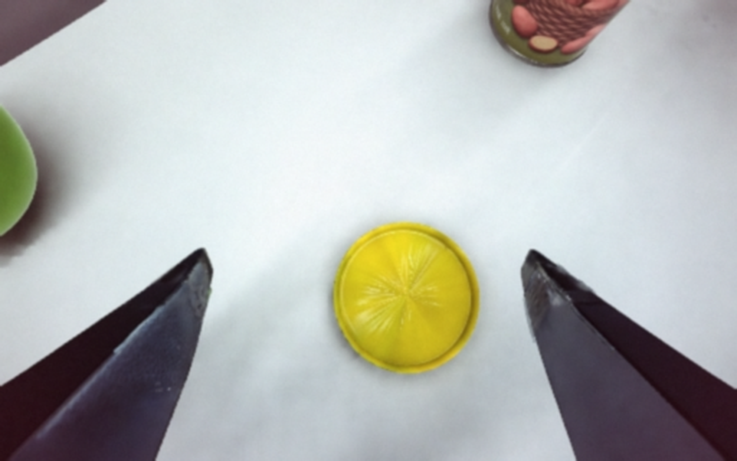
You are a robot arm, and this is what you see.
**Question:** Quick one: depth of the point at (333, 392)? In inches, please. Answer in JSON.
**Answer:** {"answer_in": 6.3}

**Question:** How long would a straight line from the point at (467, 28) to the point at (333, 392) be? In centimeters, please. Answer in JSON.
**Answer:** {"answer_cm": 22.5}

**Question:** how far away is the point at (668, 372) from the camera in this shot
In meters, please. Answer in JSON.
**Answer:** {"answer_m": 0.060}

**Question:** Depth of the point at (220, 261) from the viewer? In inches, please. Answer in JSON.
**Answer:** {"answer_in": 6.7}

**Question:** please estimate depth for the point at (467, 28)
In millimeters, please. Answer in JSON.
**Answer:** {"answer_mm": 219}

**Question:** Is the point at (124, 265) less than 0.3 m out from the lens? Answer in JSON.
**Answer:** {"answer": true}

